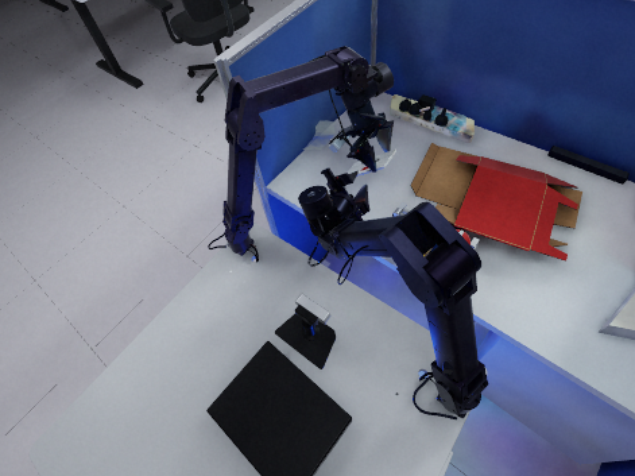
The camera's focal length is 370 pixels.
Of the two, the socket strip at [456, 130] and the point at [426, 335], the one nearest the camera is the point at [426, 335].
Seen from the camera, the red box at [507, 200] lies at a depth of 0.956 m.
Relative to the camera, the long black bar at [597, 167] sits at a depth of 1.045 m.
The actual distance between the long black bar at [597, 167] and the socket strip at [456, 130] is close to 0.366 m.
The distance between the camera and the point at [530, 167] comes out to 1.090 m.
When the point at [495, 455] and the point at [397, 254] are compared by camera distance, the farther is the point at [495, 455].
